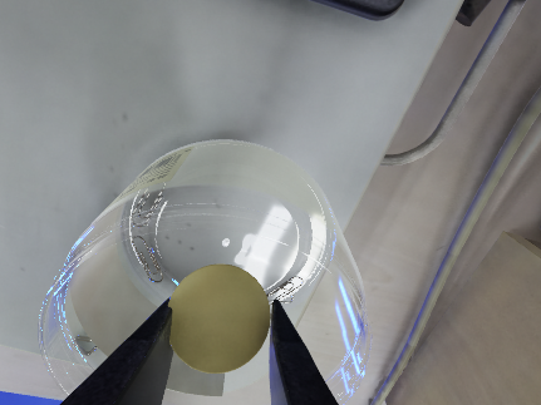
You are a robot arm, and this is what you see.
Question: How wide do my fingers need to spread to hold the pale yellow disc at (217, 294) (centimetres)? Round it. Use a full sentence.
Answer: Edge to edge, the pale yellow disc at (217, 294) spans 3cm.

Question: Depth of the pale yellow disc at (217, 294) from the viewer (centimetres)? Round it. Use a full sentence.
Answer: The pale yellow disc at (217, 294) lies at roughly 10cm from the camera.

